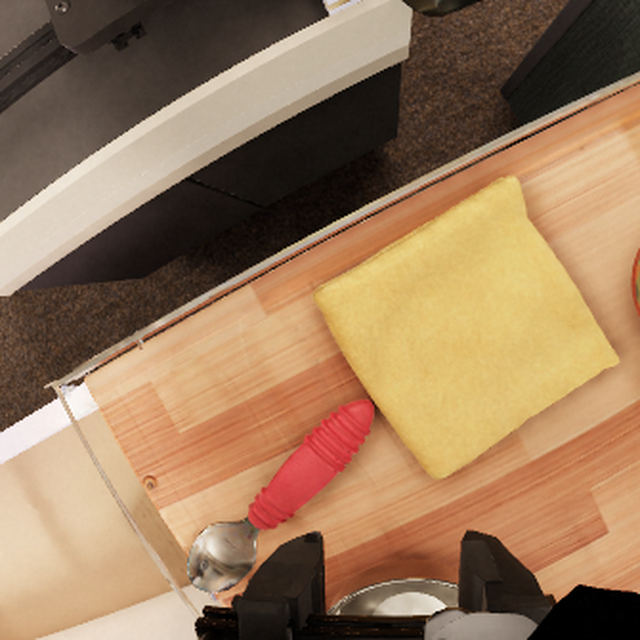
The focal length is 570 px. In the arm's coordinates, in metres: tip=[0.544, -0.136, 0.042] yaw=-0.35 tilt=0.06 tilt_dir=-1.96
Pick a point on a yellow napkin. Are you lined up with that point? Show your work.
Yellow napkin: pixel (480, 314)
Spot straight below the gripper: (392, 465)
Offset right in the image ≈ 0.038 m
Offset up in the image ≈ 0.073 m
Image right, in the arm's axes = (cos(yaw), sin(yaw)) = (cos(-0.35), sin(-0.35)) = (0.939, -0.343)
Image up, in the arm's axes = (-sin(yaw), cos(yaw)) = (0.343, 0.939)
Move = offset right * image right + offset up * image up = 0.038 * (0.939, -0.343) + 0.073 * (0.343, 0.939) = (0.061, 0.056) m
Goal = tip + move = (0.544, -0.136) + (0.061, 0.056) = (0.605, -0.080) m
Distance to move = sqrt(0.061^2 + 0.056^2) = 0.083 m
Lined up (within 0.02 m)? 0.083 >= 0.02, so no
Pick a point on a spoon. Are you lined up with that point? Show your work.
Spoon: pixel (289, 490)
Spot straight below the gripper: (392, 465)
Offset right in the image ≈ -0.047 m
Offset up in the image ≈ -0.006 m
Image right, in the arm's axes = (cos(yaw), sin(yaw)) = (cos(-0.35), sin(-0.35)) = (0.939, -0.343)
Image up, in the arm's axes = (-sin(yaw), cos(yaw)) = (0.343, 0.939)
Move = offset right * image right + offset up * image up = -0.047 * (0.939, -0.343) + (-0.006) * (0.343, 0.939) = (-0.046, 0.010) m
Goal = tip + move = (0.544, -0.136) + (-0.046, 0.010) = (0.498, -0.126) m
Distance to move = sqrt((-0.046)^2 + 0.010^2) = 0.047 m
Lined up (within 0.02 m)? 0.047 >= 0.02, so no
